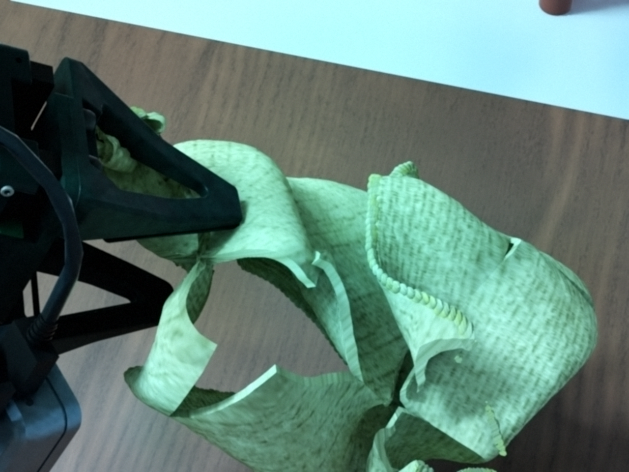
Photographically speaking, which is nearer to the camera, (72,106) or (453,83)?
(72,106)

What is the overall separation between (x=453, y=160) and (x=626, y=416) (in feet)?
0.55

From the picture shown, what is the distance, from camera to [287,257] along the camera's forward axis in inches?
22.05

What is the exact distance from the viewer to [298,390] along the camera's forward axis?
553mm

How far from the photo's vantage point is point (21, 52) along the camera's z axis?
21.36 inches

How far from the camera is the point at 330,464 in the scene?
58.2 cm

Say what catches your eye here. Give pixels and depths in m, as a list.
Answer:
- light green cloth (448, 377): 0.611 m

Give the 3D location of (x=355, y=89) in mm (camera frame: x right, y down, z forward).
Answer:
(22, -78, 866)

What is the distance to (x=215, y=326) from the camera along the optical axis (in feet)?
2.57

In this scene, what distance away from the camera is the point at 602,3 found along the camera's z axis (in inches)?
42.16

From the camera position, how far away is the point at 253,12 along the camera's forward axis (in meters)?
1.07

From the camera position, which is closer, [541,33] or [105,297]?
[105,297]

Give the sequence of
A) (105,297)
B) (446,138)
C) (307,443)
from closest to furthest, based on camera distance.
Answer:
(307,443)
(105,297)
(446,138)

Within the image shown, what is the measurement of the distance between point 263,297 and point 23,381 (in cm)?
30.5

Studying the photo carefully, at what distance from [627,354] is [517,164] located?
0.397 feet

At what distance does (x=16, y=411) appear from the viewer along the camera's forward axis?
1.637 ft

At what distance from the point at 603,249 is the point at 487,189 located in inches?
2.61

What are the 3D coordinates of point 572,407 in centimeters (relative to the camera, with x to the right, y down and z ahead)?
(11.9, 8.0, 75.5)
